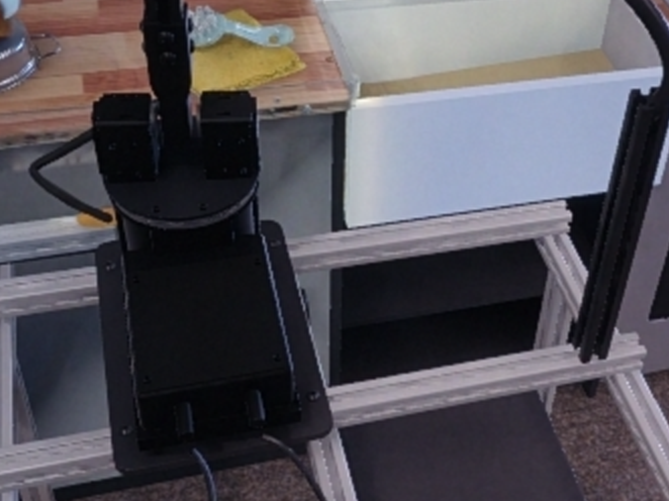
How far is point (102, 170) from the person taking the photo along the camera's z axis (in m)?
0.710

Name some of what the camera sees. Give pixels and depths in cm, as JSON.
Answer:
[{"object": "light blue brush", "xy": [205, 27], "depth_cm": 97.7}]

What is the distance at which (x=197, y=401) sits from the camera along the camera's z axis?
663mm

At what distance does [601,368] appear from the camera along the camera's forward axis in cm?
76.3

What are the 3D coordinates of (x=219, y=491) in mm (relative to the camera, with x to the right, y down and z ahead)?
(-127, 272, 1296)

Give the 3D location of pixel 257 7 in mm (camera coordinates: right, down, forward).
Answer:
(-72, -231, 1062)

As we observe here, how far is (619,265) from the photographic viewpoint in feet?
2.269

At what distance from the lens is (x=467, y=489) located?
2.555 feet

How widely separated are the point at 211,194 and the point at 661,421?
1.101 ft

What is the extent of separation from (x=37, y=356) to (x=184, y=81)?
53.2 cm

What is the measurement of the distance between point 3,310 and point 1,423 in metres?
0.088

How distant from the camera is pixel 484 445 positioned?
2.642 feet

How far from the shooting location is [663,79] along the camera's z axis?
59.5cm

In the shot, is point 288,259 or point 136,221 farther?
point 288,259

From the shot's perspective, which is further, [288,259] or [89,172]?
[89,172]

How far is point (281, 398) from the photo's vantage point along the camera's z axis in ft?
2.226

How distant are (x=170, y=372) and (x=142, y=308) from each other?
54 mm
